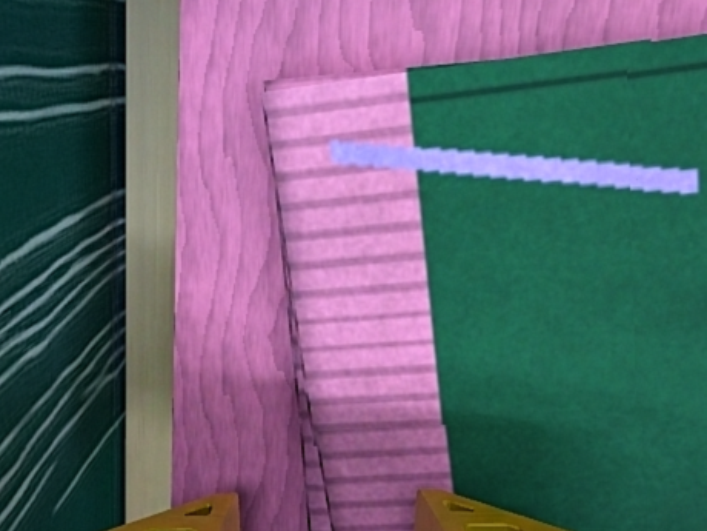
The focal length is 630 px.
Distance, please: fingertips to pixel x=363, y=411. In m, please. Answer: 0.025 m
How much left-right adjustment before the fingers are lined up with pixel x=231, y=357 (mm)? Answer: left by 25 mm
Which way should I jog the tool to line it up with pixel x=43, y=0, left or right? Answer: left
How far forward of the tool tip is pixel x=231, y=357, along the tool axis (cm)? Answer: 2.7 cm
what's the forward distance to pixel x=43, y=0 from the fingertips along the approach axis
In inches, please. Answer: 2.7 in
